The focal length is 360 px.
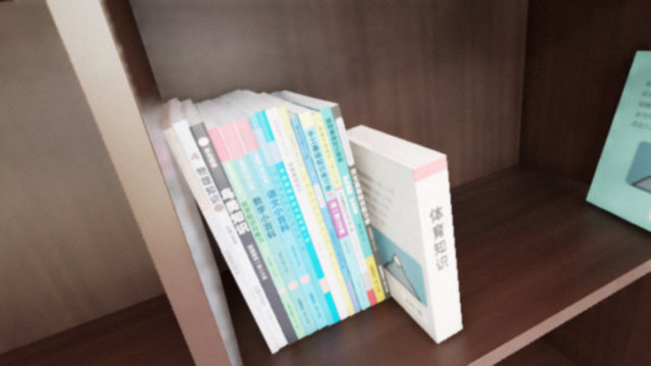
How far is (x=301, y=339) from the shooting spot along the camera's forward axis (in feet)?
1.228

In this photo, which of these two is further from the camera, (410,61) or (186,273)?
(410,61)

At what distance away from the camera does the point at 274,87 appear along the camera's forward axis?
0.458 metres

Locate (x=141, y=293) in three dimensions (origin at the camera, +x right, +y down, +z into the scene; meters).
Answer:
(-0.243, 0.146, 0.472)

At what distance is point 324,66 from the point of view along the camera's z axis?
1.561 ft

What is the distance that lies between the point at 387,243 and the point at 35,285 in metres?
0.412

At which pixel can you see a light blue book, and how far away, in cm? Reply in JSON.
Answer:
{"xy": [317, 312], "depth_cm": 37.3}

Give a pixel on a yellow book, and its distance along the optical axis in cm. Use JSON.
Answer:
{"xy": [284, 118], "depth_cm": 29.4}

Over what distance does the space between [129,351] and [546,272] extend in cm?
47.9

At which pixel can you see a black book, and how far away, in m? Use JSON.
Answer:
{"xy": [247, 244], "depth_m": 0.314}

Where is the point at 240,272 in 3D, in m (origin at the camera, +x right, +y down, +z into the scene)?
(-0.076, 0.081, 0.319)

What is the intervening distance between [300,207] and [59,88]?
0.285 m

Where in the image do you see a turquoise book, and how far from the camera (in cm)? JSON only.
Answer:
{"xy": [323, 182], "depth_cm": 32.7}

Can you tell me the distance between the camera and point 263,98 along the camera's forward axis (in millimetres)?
350

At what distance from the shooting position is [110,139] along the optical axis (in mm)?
153

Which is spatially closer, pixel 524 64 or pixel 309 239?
pixel 309 239

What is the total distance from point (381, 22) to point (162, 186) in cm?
42.0

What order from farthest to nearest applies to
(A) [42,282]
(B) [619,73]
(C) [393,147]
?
(B) [619,73]
(A) [42,282]
(C) [393,147]

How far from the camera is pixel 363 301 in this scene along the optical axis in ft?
1.291

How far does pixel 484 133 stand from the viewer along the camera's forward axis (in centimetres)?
62.8

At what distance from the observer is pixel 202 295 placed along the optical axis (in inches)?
7.61

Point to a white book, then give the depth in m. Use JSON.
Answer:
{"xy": [181, 133], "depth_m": 0.265}

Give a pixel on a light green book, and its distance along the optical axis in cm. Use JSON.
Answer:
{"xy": [233, 173], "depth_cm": 29.1}
